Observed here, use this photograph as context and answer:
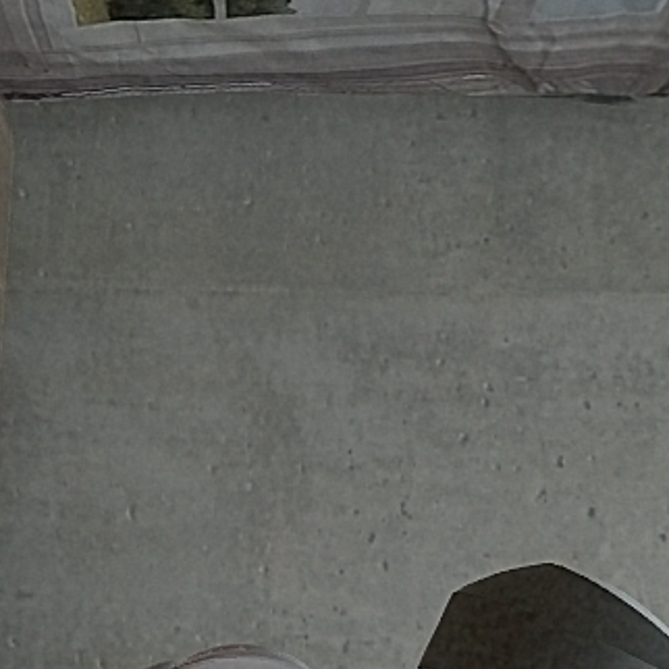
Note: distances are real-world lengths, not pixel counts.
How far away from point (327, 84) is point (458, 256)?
0.22 m

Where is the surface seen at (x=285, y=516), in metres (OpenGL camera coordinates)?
(-0.049, -0.182, -0.950)

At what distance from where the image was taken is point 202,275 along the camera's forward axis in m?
1.02

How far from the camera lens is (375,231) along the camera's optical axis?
105.5cm

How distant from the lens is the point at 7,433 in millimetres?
949

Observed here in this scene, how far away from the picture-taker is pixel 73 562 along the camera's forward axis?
0.92 meters

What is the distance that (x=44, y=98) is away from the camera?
1.00 metres

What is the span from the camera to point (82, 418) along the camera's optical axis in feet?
3.15

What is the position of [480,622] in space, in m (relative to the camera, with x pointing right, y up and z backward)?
(0.052, -0.103, -0.343)

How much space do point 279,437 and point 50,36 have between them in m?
0.43

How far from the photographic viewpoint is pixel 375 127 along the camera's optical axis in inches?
43.00

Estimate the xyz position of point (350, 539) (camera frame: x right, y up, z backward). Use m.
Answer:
(0.015, -0.204, -0.949)

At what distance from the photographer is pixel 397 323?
102.5cm

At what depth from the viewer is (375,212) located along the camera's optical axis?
3.482 feet
